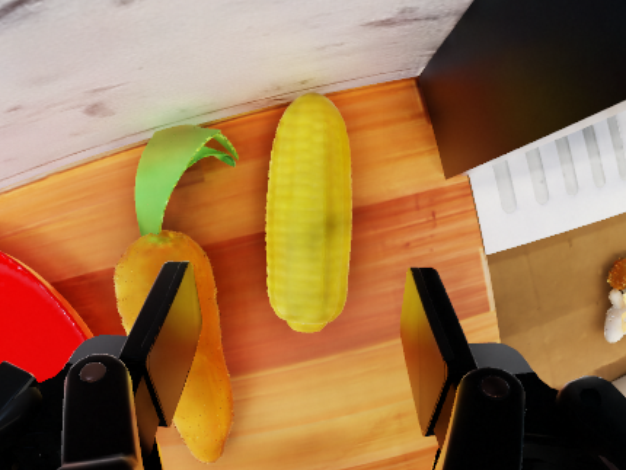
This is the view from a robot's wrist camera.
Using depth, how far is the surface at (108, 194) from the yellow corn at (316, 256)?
0.101m

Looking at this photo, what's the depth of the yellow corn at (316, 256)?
0.150m

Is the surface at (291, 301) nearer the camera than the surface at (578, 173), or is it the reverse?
the surface at (291, 301)

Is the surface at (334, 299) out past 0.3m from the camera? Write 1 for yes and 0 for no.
0

